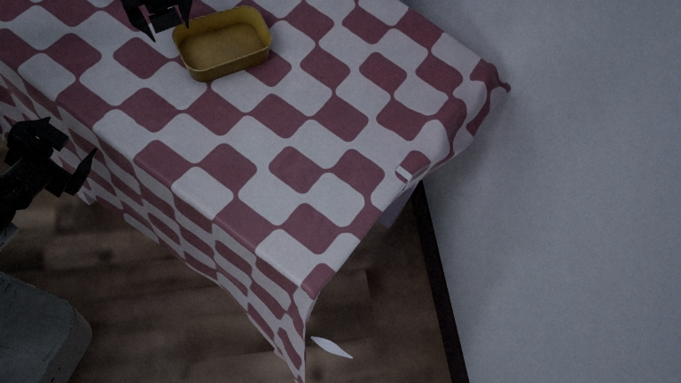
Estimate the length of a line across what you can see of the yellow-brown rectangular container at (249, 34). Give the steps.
Actual size ≈ 16.8 cm
Opposite edges: (181, 56), (267, 28)
Size in the image = √((267 - 181)² + (56 - 28)²) = 90 px
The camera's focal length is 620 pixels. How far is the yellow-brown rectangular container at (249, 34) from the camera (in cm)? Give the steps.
Distance = focal length · actual size / size in the image = 620 · 16.8 / 90 = 115.7 cm
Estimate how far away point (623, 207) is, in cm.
98.3
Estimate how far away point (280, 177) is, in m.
1.080
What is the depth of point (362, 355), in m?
1.746
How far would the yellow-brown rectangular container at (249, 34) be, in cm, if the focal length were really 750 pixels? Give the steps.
Distance = focal length · actual size / size in the image = 750 · 16.8 / 90 = 140.0 cm
